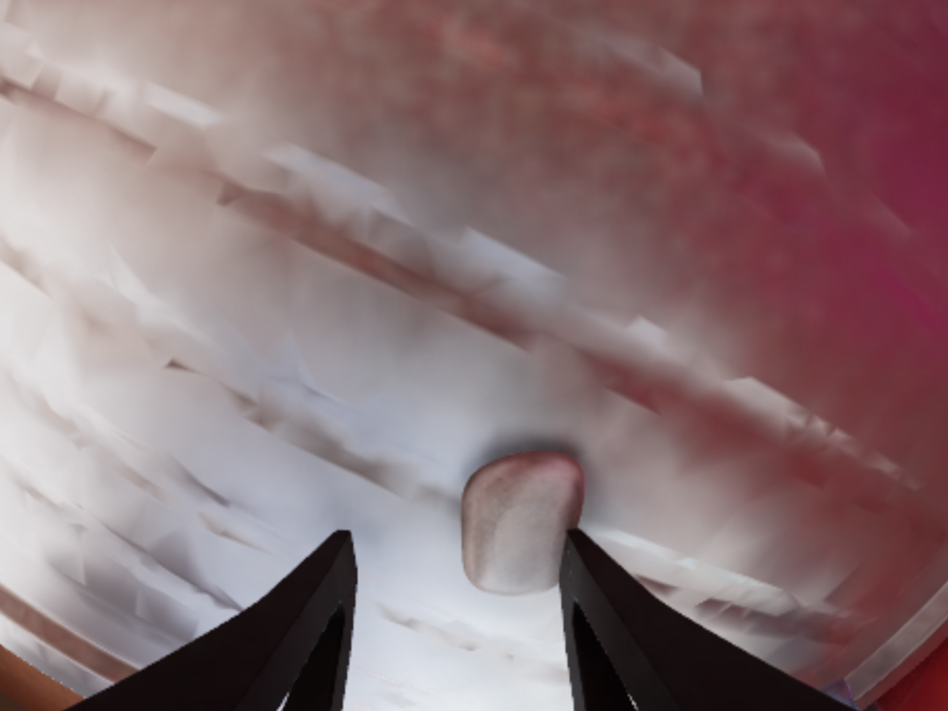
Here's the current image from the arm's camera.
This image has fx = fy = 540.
- Left of the end effector or right of it, where's the point at (516,653)?
- right
- To grab the point at (564,660), do I steer left or right?
- right
- What's the lateral misalignment of the point at (183,539) relative to the jaws?
- left: 66mm
- How far in front of the tool tip does the point at (564,660) sit along the approach axis, ignoring sideways offset?
- 5mm
- What's the camera depth reading for the point at (183,539)?
- 113mm
- Tell me the distance from the viewpoint to the point at (516,653).
- 122mm
